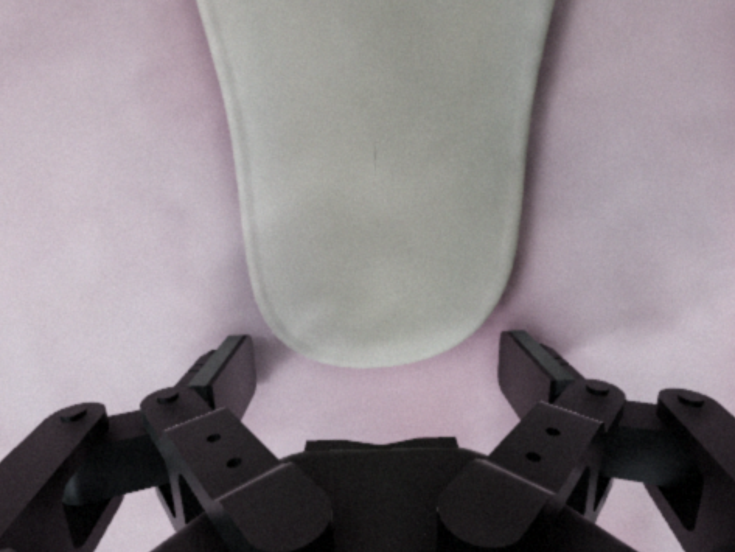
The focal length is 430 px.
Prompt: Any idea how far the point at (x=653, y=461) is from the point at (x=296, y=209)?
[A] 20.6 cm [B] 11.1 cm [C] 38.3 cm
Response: [B] 11.1 cm

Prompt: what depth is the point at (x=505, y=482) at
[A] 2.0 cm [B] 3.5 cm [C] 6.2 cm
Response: [C] 6.2 cm

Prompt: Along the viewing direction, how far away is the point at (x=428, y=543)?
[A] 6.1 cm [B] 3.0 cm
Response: [A] 6.1 cm

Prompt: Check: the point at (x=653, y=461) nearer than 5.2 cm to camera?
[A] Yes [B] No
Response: [B] No

